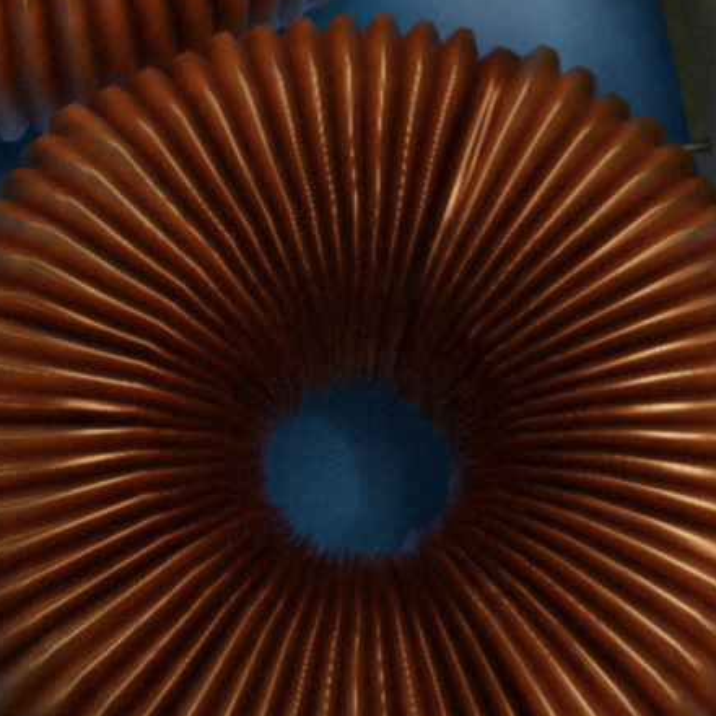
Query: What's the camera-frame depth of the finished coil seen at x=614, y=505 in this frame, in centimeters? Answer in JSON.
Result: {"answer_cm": 10.8}
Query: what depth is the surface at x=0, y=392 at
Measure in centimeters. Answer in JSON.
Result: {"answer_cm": 10.9}
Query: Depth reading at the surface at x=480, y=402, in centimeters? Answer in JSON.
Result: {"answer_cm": 11.5}
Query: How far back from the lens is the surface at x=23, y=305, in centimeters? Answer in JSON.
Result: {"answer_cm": 11.0}
